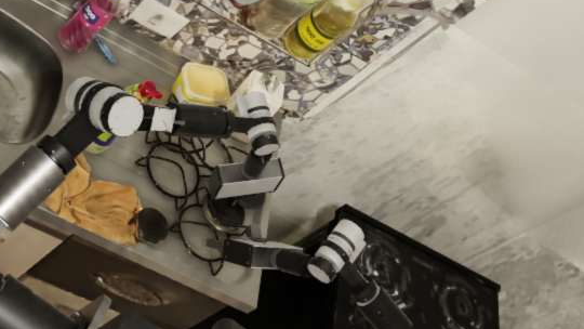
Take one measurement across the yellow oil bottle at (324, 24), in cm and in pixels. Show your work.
Physical span ~ 8.3 cm
Endpoints: (312, 10), (336, 38)
Span in the image = sqrt((336 - 312)**2 + (38 - 10)**2) = 37 px
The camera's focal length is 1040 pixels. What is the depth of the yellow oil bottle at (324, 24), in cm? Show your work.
Distance = focal length * physical span / span in the image = 1040 * 8.3 / 37 = 233.3 cm
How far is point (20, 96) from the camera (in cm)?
229.0
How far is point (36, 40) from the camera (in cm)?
226.3
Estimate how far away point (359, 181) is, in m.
2.75
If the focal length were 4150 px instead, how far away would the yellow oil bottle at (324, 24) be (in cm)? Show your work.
Distance = focal length * physical span / span in the image = 4150 * 8.3 / 37 = 930.9 cm
